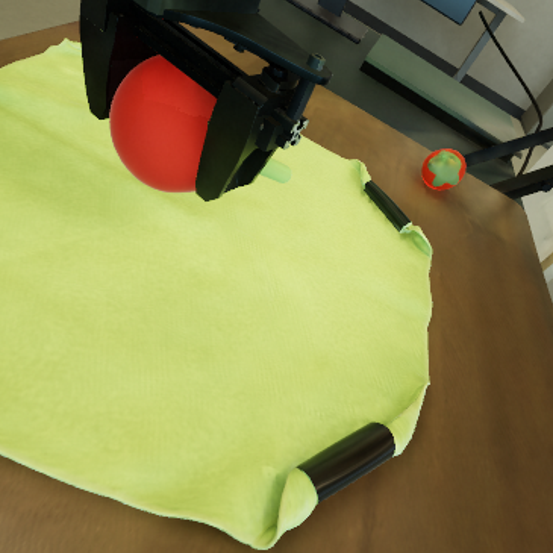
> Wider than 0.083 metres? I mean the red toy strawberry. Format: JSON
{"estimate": false}
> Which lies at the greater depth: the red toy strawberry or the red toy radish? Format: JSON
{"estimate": "red toy strawberry"}
